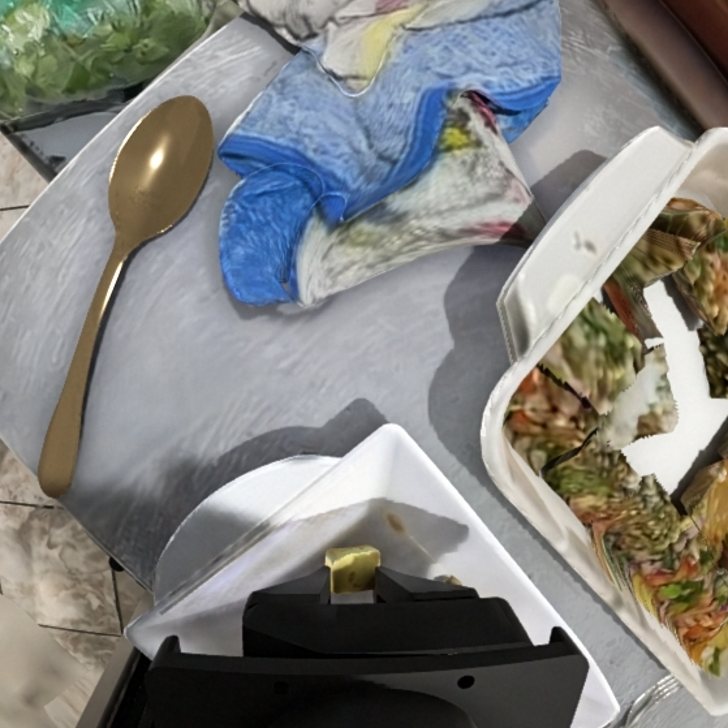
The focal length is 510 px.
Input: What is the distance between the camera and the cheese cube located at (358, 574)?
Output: Close to 18.7 cm.
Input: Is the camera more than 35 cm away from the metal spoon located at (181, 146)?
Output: no
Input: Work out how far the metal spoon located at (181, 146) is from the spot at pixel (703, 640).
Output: About 38.0 cm, straight-line.
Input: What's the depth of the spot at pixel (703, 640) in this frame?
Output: Its depth is about 23.1 cm.
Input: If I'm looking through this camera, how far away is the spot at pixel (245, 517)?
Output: Close to 16.5 cm.
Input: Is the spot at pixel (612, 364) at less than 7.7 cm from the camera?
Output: no
